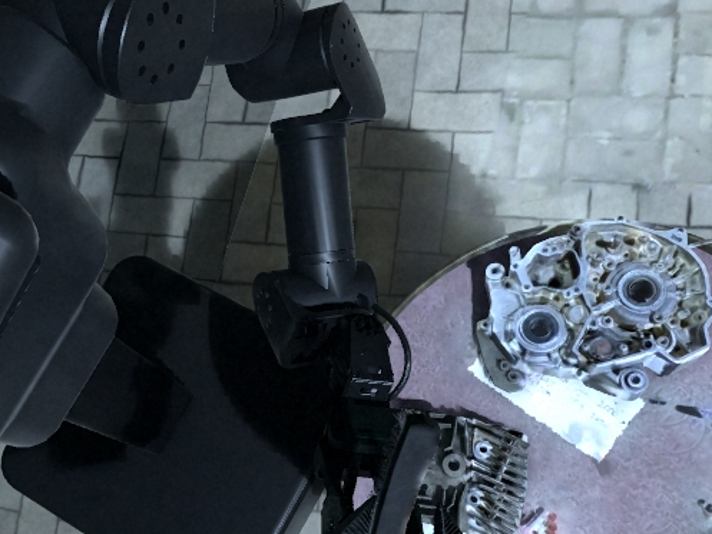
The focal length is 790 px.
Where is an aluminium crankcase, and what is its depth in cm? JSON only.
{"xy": [588, 284], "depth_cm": 91.7}
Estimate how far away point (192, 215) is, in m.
2.054
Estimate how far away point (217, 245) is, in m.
2.024
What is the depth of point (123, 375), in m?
1.289
